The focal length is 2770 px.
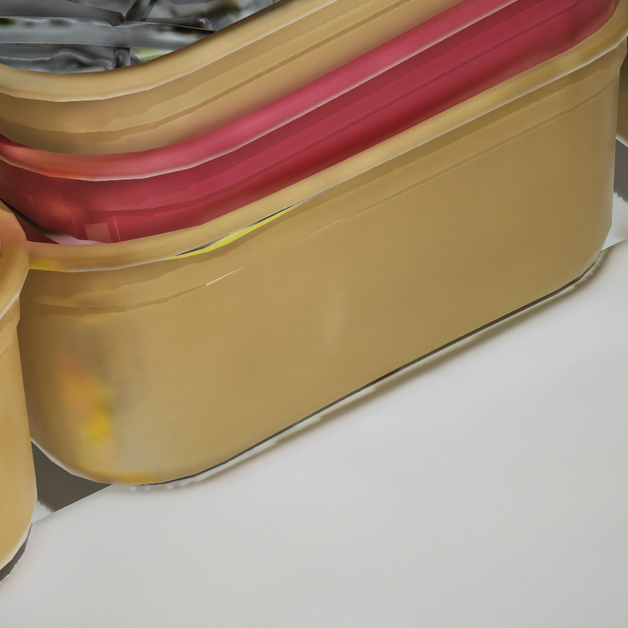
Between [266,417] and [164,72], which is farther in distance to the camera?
[266,417]

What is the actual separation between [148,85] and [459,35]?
3.01 inches

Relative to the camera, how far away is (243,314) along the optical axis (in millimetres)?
564

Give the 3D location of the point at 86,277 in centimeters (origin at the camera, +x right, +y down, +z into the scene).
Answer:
(-4.5, -0.7, 54.4)

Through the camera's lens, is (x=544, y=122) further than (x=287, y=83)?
Yes

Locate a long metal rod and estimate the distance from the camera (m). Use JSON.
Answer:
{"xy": [100, 29], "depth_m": 0.587}

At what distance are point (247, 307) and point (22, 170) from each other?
5.7 cm

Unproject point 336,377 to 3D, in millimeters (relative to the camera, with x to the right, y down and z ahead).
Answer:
(5, 14, 594)

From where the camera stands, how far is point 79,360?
0.561 m

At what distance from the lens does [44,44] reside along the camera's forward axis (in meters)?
0.600

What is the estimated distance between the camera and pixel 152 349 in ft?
1.830

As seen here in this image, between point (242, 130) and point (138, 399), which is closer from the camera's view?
point (242, 130)

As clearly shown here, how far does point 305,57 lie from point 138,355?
0.231ft

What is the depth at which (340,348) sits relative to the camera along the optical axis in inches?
23.22

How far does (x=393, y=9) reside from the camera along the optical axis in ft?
1.788

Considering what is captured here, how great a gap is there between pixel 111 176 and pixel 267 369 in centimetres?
7.2

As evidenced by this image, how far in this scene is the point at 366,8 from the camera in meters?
0.538

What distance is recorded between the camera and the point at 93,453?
0.578 metres
